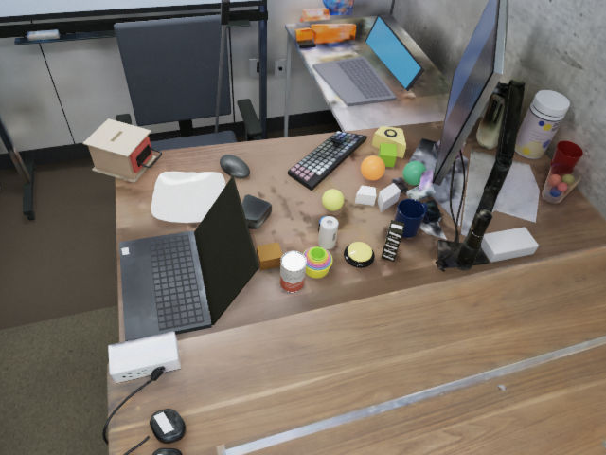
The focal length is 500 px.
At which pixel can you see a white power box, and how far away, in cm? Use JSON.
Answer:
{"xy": [122, 369], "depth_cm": 103.0}

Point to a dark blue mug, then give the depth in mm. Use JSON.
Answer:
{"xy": [413, 215], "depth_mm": 1467}

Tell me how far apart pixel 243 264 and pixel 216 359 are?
223 millimetres

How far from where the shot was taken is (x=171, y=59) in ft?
6.507

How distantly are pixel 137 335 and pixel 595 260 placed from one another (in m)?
1.224

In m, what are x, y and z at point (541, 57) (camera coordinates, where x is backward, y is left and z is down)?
(-1.704, -0.819, -0.584)

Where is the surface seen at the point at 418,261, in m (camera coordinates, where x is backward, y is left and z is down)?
(-1.395, -0.326, 0.095)

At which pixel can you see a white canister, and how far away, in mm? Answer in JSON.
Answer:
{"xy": [533, 132], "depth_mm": 1655}

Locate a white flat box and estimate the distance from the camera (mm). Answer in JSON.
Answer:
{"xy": [502, 240], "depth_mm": 1409}

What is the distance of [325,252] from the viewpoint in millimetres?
1310

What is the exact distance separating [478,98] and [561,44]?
0.633 metres

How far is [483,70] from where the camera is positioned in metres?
1.272

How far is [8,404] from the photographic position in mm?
1869

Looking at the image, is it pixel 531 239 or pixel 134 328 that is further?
pixel 531 239

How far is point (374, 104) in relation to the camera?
82.72 inches

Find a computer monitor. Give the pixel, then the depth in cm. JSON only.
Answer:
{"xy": [468, 97], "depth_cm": 135.4}

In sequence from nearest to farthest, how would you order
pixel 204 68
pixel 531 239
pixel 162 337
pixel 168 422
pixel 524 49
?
pixel 168 422, pixel 162 337, pixel 531 239, pixel 524 49, pixel 204 68

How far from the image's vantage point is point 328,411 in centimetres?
104.4

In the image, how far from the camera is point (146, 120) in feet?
7.070

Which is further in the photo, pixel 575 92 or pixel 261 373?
pixel 575 92

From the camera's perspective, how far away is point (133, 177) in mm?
1533

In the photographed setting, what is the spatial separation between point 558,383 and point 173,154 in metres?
1.274

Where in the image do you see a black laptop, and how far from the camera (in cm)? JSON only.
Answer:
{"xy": [156, 288], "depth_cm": 126.2}
